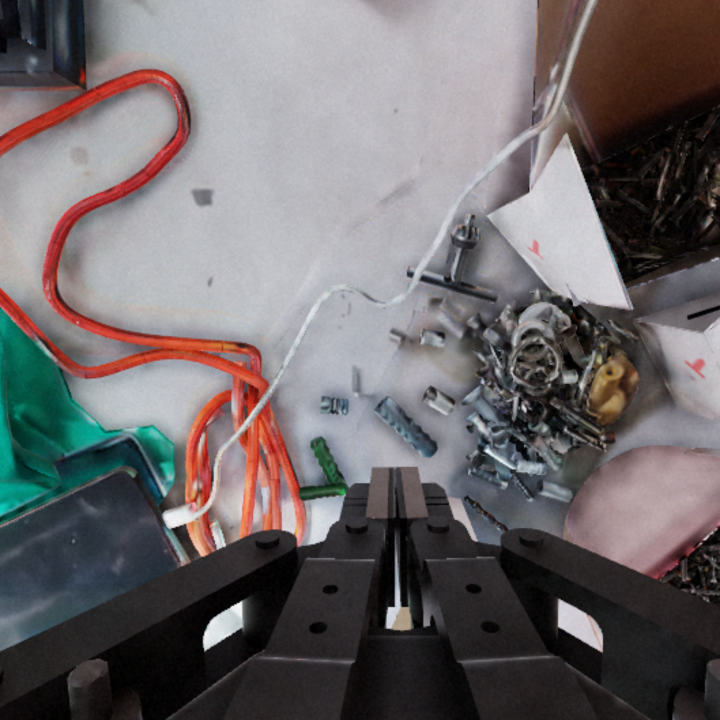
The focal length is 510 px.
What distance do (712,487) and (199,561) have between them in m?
0.251

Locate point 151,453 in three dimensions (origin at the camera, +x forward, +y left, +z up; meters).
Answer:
(0.295, 0.118, -0.054)

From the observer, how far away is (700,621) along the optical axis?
2.99 inches

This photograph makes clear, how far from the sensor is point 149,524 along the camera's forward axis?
0.946 feet

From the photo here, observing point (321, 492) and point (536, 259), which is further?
point (321, 492)

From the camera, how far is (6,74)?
0.243 metres

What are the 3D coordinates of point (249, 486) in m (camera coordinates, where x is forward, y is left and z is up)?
(0.278, 0.059, -0.069)

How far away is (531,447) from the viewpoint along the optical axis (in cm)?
27.8

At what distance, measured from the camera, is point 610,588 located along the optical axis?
0.085 m

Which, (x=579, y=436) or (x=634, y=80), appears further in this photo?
(x=579, y=436)

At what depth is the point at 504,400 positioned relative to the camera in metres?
0.280

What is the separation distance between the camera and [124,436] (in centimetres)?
29.3

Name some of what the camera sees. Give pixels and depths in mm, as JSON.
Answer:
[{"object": "ribbed wall plug", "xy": [383, 410], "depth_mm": 281}, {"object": "orange coiled cable", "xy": [67, 110], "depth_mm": 254}]

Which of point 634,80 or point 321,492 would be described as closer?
point 634,80

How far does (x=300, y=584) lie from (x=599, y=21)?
20.1 cm

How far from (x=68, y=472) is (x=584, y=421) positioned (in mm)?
289

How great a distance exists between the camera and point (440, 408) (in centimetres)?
28.4

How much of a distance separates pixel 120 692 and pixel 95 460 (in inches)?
9.74
